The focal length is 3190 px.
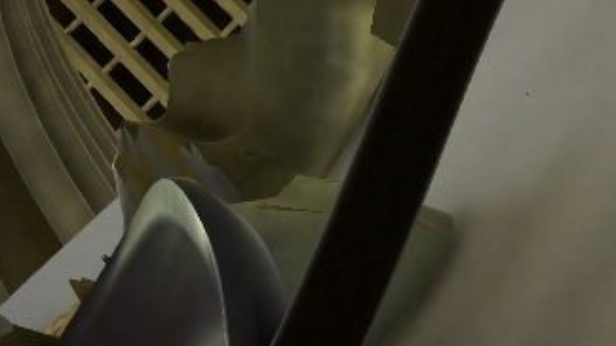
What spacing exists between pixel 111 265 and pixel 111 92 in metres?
1.034

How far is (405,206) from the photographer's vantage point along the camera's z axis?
1.857 feet

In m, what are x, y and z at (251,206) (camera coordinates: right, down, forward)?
(-0.012, 0.007, 0.664)

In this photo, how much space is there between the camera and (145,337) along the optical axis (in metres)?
0.594

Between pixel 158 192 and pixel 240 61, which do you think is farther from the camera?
pixel 240 61

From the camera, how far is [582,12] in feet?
2.307

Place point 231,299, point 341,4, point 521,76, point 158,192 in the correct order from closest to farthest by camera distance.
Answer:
point 231,299 < point 158,192 < point 521,76 < point 341,4

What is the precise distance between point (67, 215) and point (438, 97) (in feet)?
1.610

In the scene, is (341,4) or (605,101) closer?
(605,101)

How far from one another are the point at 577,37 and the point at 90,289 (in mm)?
133

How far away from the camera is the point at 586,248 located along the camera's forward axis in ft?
1.971

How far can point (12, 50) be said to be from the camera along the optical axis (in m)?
1.097

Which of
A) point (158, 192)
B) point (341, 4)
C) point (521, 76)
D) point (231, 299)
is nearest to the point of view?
point (231, 299)

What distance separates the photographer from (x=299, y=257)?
645 millimetres

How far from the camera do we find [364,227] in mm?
561

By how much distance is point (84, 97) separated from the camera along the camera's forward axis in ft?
3.753

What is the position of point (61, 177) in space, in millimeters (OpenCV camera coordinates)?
(-82, 2, 1060)

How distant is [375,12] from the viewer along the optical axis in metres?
0.802

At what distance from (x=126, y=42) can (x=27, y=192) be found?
0.558 m

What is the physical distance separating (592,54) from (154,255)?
0.121 metres

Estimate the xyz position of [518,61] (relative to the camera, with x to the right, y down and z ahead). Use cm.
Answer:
(4.7, -2.5, 71.5)

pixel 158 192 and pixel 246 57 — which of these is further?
pixel 246 57

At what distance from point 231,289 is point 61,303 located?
0.324 metres
